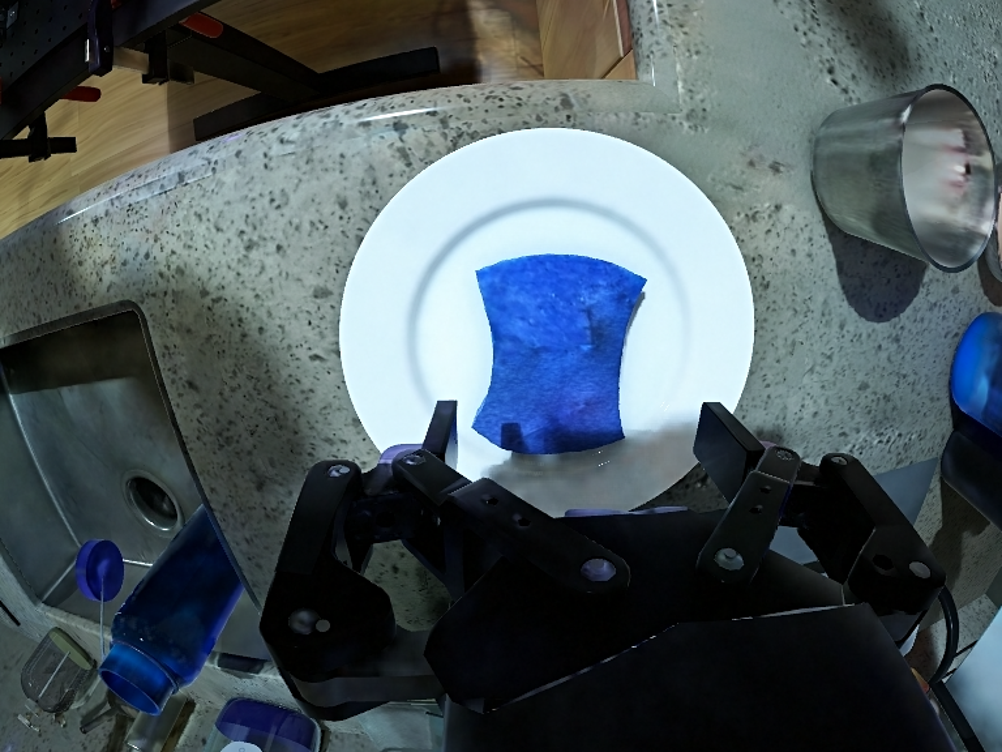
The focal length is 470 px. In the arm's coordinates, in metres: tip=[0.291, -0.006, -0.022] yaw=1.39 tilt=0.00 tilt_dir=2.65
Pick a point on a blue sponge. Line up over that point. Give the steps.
Blue sponge: at (572, 327)
Spot straight below the gripper: (558, 356)
Error right in the picture: about 0.005 m
Error up in the picture: about 0.015 m
Picture right, in the arm's axes = (cos(yaw), sin(yaw)) = (cos(1.39), sin(1.39)) = (0.180, 0.984)
Picture up, in the arm's axes = (-sin(yaw), cos(yaw)) = (-0.984, 0.180)
Move = error right * picture right + error up * picture up = 0.005 * (0.180, 0.984) + 0.015 * (-0.984, 0.180) = (-0.014, 0.008) m
New position = tip + move = (0.291, -0.006) + (-0.014, 0.008) = (0.277, 0.002) m
Distance to move = sqrt((-0.014)^2 + 0.008^2) = 0.016 m
Lined up before the move (within 0.02 m)? 0.016 < 0.02, so yes
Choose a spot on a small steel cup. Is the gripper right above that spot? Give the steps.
Small steel cup: at (913, 197)
Spot straight below the gripper: (558, 356)
Error right in the picture: about 0.227 m
Error up in the picture: about 0.110 m
Picture right, in the arm's axes = (cos(yaw), sin(yaw)) = (cos(1.39), sin(1.39)) = (0.180, 0.984)
Picture up, in the arm's axes = (-sin(yaw), cos(yaw)) = (-0.984, 0.180)
Move = error right * picture right + error up * picture up = 0.227 * (0.180, 0.984) + 0.110 * (-0.984, 0.180) = (-0.067, 0.243) m
New position = tip + move = (0.291, -0.006) + (-0.067, 0.243) = (0.224, 0.237) m
Distance to move = sqrt((-0.067)^2 + 0.243^2) = 0.252 m
Lined up (within 0.02 m)? 0.252 >= 0.02, so no
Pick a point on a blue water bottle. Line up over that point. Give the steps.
Blue water bottle: at (172, 602)
Spot straight below the gripper: (558, 356)
Error right in the picture: about -0.307 m
Error up in the picture: about -0.219 m
Picture right, in the arm's axes = (cos(yaw), sin(yaw)) = (cos(1.39), sin(1.39)) = (0.180, 0.984)
Picture up, in the arm's axes = (-sin(yaw), cos(yaw)) = (-0.984, 0.180)
Move = error right * picture right + error up * picture up = -0.307 * (0.180, 0.984) + (-0.219) * (-0.984, 0.180) = (0.160, -0.342) m
New position = tip + move = (0.291, -0.006) + (0.160, -0.342) = (0.451, -0.348) m
Distance to move = sqrt(0.160^2 + (-0.342)^2) = 0.378 m
Lined up before the move (within 0.02 m)? 0.378 >= 0.02, so no
